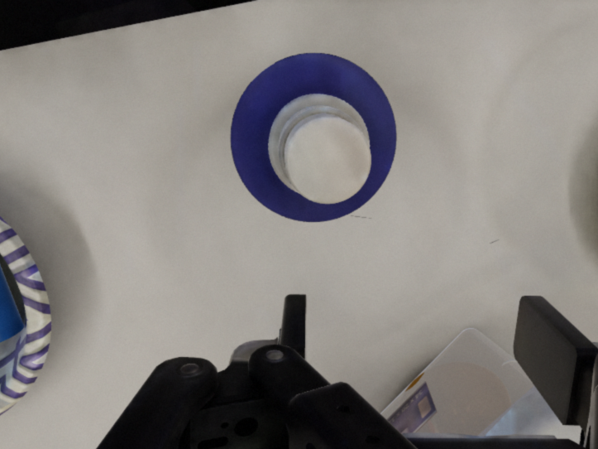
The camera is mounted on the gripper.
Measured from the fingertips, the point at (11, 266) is 20.6cm away.
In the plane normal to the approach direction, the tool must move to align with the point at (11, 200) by 20.3cm to the left and 0.8cm up.
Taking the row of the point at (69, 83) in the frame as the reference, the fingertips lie below it.
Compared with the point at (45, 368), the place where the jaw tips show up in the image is higher.
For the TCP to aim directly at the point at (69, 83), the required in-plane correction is 16.3cm to the left and 7.2cm up.
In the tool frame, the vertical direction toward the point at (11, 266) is down.
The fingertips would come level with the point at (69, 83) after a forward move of 13.2cm.
